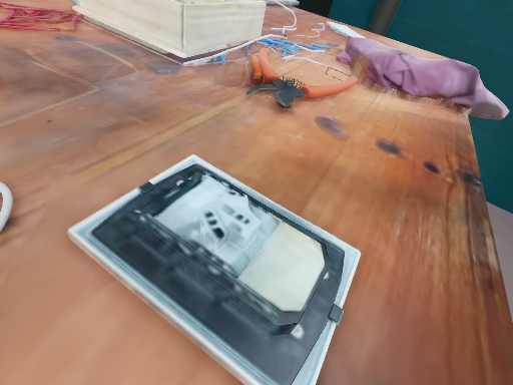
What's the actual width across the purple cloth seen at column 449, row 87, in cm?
6.7
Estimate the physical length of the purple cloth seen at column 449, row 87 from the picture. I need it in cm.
27.4
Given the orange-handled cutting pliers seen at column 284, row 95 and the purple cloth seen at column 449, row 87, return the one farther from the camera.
purple cloth
